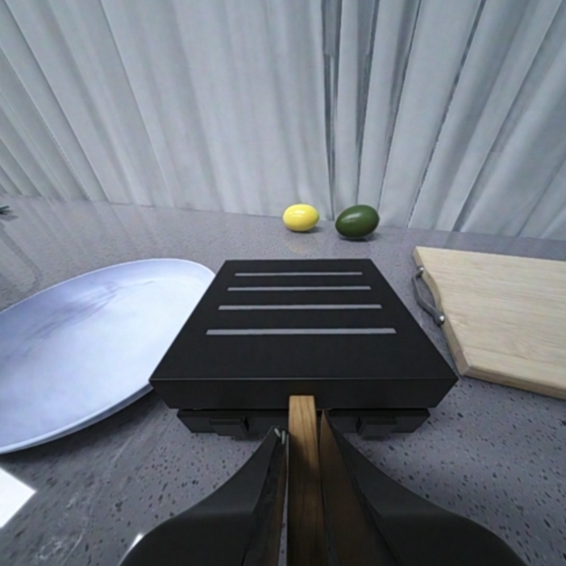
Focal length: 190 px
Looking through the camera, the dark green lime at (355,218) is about 35.7 cm away.
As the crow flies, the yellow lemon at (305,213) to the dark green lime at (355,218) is 10.3 cm.
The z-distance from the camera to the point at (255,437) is 13.6 cm.
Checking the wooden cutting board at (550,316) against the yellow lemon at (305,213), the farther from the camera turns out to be the yellow lemon.
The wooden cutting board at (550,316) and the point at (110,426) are 41.1 cm apart.
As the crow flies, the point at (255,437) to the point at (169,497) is 5.5 cm.
